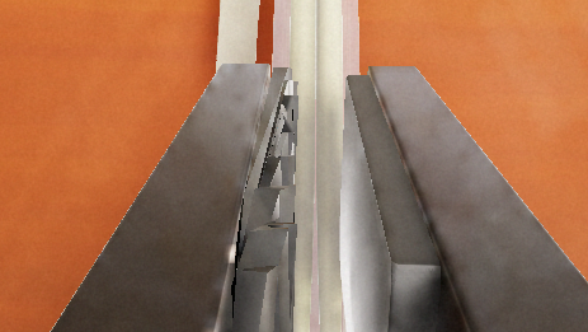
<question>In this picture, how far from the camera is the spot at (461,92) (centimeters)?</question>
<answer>approx. 12.6cm</answer>
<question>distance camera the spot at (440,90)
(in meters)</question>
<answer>approx. 0.126m</answer>
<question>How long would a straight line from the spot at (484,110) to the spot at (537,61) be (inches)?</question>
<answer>approx. 0.7in</answer>
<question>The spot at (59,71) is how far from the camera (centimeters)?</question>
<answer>approx. 12.8cm</answer>
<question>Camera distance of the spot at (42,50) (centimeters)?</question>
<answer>approx. 13.0cm</answer>
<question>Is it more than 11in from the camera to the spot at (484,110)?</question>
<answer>no</answer>
